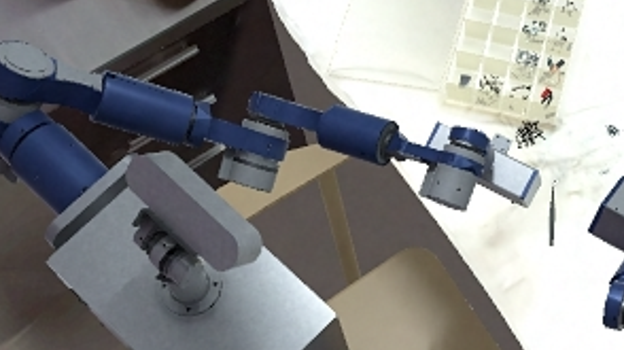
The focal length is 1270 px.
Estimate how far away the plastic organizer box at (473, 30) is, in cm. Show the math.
Real size ≈ 38.6 cm
Endpoints: (346, 5), (572, 51)
Size in the image = √((572 − 346)² + (51 − 5)²) = 231 px
Distance = focal length × real size / size in the image = 1270 × 38.6 / 231 = 212.2 cm
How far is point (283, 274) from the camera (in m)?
1.401
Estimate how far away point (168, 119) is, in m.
1.589
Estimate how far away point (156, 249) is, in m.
1.272
